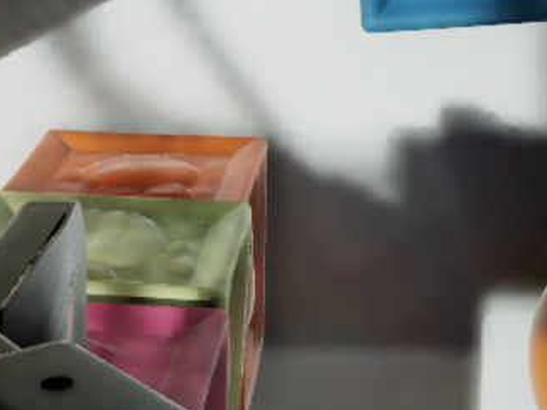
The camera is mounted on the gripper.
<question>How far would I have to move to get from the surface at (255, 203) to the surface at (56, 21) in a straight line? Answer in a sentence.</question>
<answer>They're about 2.5 inches apart.</answer>
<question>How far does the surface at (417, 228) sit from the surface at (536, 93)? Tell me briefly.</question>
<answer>Around 1.7 inches.</answer>
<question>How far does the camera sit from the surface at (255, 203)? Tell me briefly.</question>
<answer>About 13.7 inches.</answer>
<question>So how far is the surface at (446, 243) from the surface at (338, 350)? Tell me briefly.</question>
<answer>Straight line: 1.5 inches.</answer>
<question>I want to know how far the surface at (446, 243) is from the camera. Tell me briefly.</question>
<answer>Close to 13.9 inches.</answer>
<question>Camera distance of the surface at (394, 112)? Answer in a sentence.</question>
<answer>That's 13.5 inches.</answer>
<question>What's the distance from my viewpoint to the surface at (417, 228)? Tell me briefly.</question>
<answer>Close to 13.9 inches.</answer>
